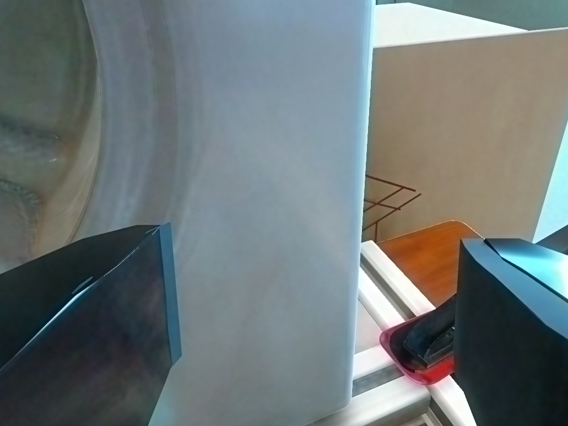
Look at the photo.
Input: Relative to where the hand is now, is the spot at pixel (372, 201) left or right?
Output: Right
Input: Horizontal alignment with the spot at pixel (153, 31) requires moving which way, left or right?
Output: Left
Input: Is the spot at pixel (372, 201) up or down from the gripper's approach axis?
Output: Down
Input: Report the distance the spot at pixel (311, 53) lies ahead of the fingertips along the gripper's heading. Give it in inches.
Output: 2.3 in
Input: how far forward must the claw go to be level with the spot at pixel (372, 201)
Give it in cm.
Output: 33.6 cm
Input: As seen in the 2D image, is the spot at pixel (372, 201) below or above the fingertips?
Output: Above
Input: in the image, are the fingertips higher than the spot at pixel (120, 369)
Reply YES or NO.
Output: YES
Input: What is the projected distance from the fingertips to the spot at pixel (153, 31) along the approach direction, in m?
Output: 0.059 m
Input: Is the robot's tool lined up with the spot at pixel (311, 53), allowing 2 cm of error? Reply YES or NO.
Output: NO
